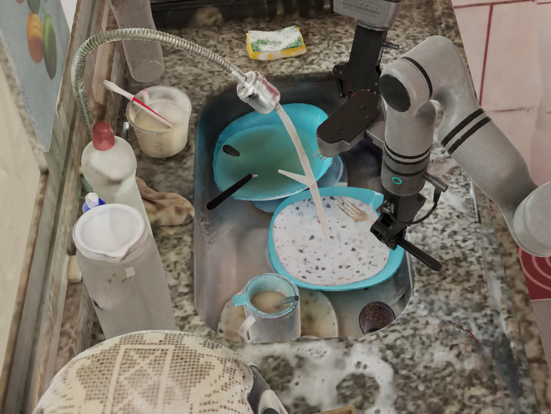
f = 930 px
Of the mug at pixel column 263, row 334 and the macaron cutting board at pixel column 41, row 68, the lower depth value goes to the macaron cutting board.
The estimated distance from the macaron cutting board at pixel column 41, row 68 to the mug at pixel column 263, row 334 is 0.50 meters.
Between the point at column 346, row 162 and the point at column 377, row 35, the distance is 0.32 meters.
